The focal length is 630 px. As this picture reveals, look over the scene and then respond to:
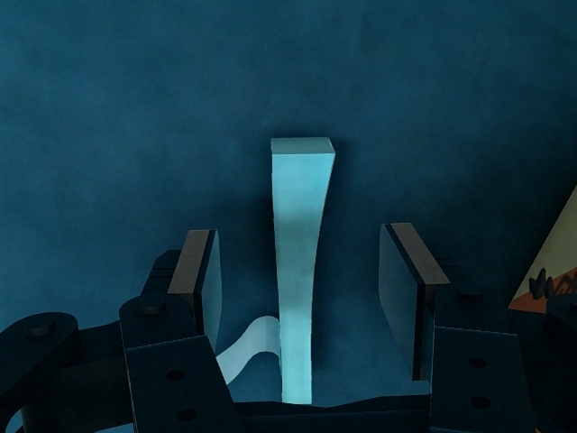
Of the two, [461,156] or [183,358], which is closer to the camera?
[183,358]

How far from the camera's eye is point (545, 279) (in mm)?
186

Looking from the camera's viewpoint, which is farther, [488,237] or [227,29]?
[488,237]

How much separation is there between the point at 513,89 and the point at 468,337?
108 mm

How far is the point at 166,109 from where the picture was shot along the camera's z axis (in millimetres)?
176

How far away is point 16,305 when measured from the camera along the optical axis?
0.638ft

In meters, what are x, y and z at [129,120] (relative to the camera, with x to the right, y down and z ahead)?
(-0.044, -0.027, 0.177)

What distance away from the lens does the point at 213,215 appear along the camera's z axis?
18.7 centimetres

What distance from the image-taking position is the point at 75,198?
7.24 inches

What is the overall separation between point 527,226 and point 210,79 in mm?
104

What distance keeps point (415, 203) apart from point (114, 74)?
9.3 centimetres

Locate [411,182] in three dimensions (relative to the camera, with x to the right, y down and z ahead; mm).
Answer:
(36, -10, 187)

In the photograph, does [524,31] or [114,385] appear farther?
[524,31]

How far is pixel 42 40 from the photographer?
0.554 ft

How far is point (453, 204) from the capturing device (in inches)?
7.46

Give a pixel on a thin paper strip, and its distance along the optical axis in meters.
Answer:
(261, 330), 0.191 meters

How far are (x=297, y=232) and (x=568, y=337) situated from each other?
0.259 ft

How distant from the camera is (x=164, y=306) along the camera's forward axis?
0.113m
